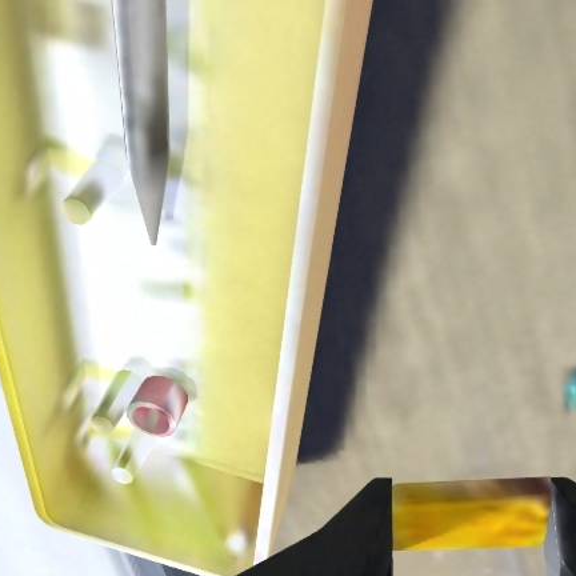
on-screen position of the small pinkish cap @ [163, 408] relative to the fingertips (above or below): above
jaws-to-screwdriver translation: left by 2in, up by 2in, forward by 1in
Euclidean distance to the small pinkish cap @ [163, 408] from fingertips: 3in
